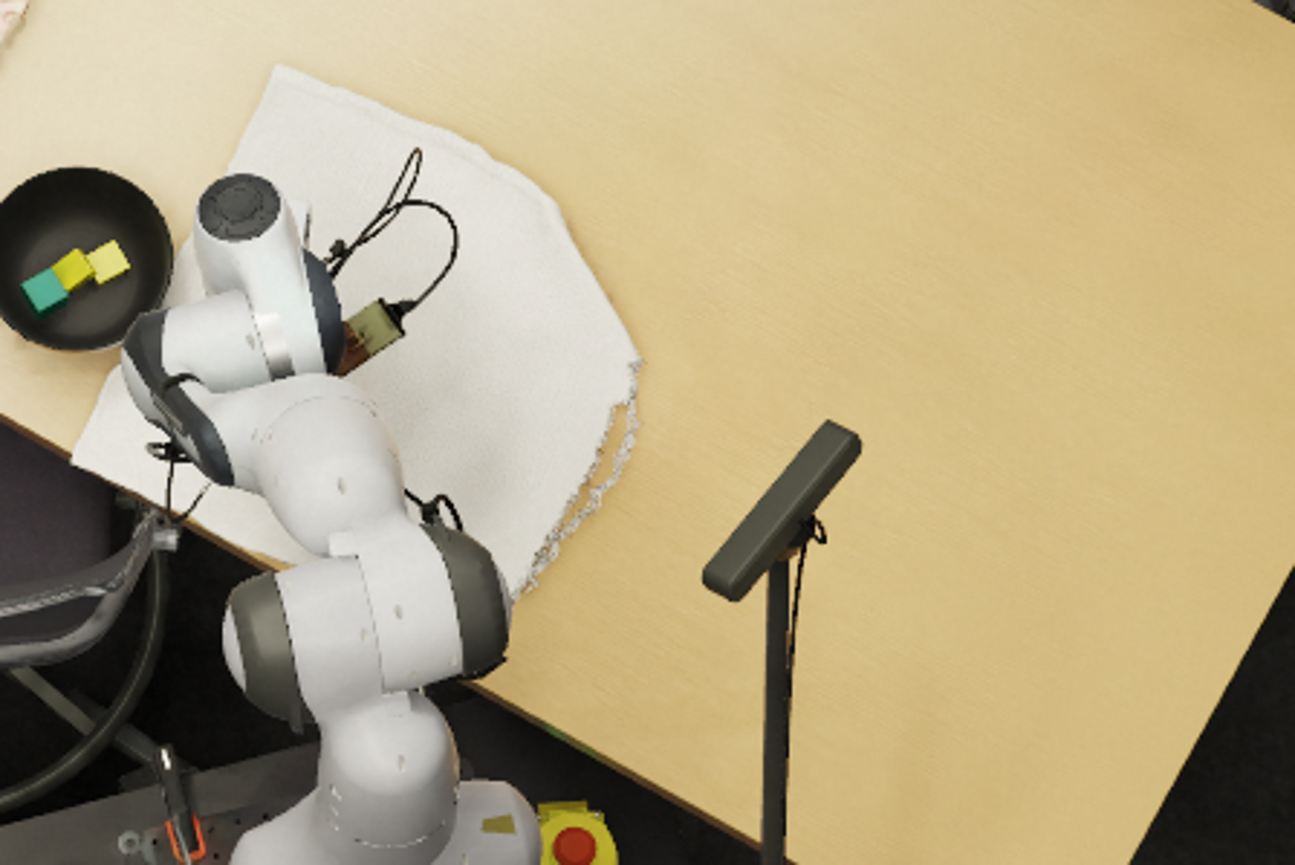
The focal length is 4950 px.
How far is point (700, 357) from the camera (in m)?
4.416
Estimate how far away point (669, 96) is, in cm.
447.6
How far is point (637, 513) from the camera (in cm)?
438.1
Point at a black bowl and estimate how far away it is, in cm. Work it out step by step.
Pixel: (33, 235)
Endpoints: (8, 325), (142, 191)
Size in pixels = sqrt((142 - 8)**2 + (325 - 191)**2) = 190 px
Actual size ~ 16.8 cm
Depth = focal length * actual size / size in pixels = 4950 * 16.8 / 190 = 437.7 cm
